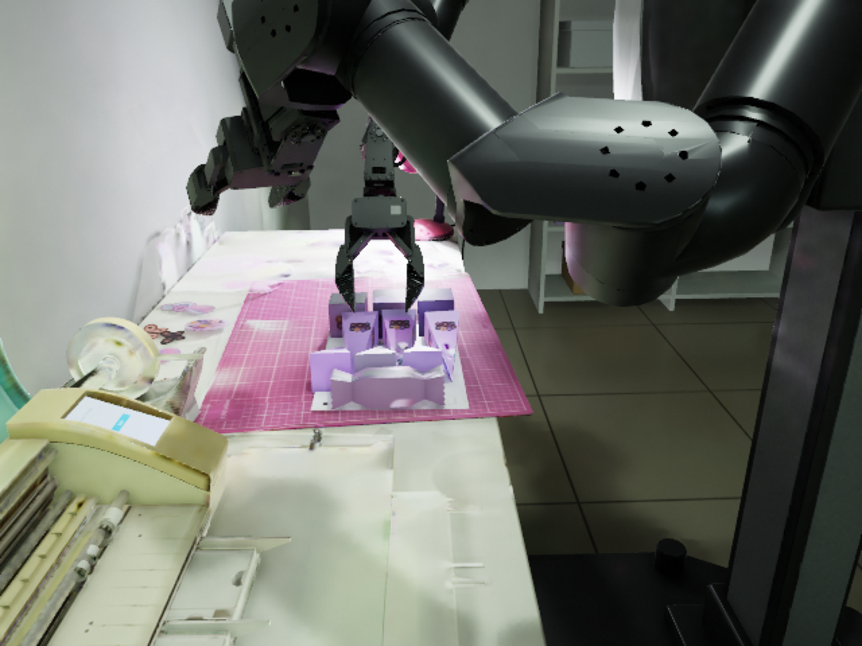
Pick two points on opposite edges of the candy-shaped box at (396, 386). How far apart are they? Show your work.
Physical span ≈ 15.0 cm
Edges: (331, 389), (444, 385)
Span in the image = √((444 − 331)² + (389 − 385)²) = 113 px
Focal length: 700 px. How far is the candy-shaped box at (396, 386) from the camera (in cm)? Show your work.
Distance = focal length × physical span / span in the image = 700 × 15.0 / 113 = 92.9 cm
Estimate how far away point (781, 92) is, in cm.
40.1
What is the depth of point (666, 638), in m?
1.157
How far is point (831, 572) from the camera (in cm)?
91.5
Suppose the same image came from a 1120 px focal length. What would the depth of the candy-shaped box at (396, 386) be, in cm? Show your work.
Distance = focal length × physical span / span in the image = 1120 × 15.0 / 113 = 148.7 cm
